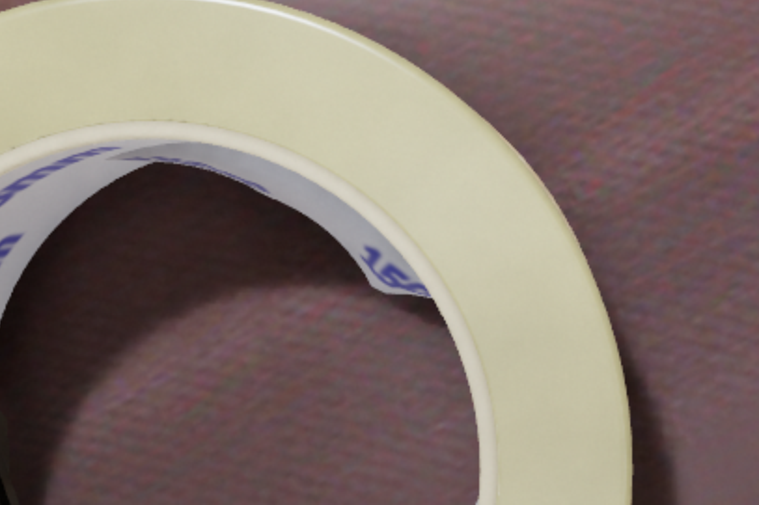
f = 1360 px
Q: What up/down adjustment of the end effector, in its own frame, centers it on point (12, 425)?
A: down by 50 millimetres
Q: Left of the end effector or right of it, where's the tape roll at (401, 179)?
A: left
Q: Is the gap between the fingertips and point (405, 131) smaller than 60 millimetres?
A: yep
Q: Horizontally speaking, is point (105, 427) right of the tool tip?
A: nope
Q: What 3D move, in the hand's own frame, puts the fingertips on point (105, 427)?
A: left by 66 millimetres; down by 50 millimetres; forward by 64 millimetres
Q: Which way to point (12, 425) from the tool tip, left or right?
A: left
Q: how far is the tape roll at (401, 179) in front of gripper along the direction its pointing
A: 41 millimetres
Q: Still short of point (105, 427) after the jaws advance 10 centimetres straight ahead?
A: nope
